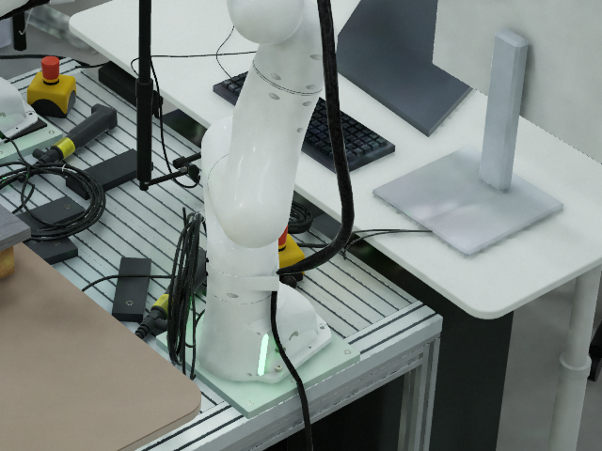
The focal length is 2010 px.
**Question:** Could you check which is nearer to the camera, the emergency stop button seen at <45, 93> or the spot at pixel <185, 355>?
**Answer:** the spot at pixel <185, 355>

**Question:** What's the distance from my viewpoint to the spot at pixel <536, 361>?
**Answer:** about 4.45 m

**Question:** Guess how far the spot at pixel <146, 323> is from the lens.
**Answer:** about 3.26 m

